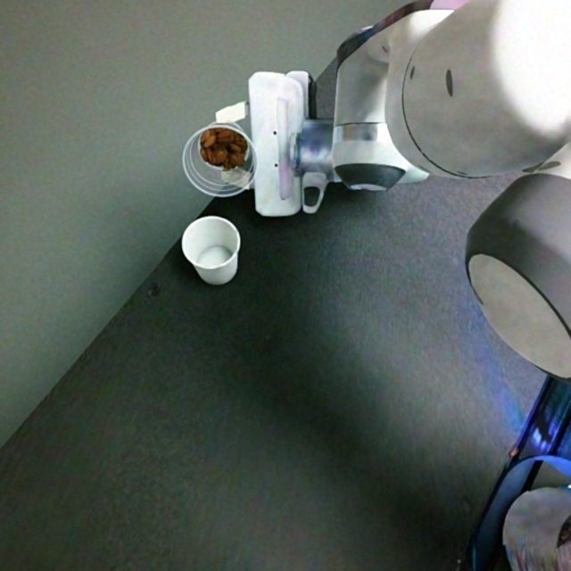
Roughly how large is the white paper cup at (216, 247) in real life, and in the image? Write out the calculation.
Physical size ≈ 8.1 cm
Edges: (192, 264), (238, 232)
Size in the image = √((238 - 192)² + (264 - 232)²) = 56 px
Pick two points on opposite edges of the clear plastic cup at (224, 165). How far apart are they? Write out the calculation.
Physical size ≈ 9.8 cm
Edges: (199, 129), (241, 191)
Size in the image = √((241 - 199)² + (191 - 129)²) = 75 px
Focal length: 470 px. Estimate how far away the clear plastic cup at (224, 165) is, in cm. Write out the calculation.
Distance from the camera = focal length · physical size / size in the image = 470 · 9.8 / 75 = 61.4 cm
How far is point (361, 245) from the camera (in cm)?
78.2
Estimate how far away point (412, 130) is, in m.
0.316
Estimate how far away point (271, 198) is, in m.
0.709
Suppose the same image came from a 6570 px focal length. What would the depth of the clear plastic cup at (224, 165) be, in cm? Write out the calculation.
Distance from the camera = focal length · physical size / size in the image = 6570 · 9.8 / 75 = 858.5 cm
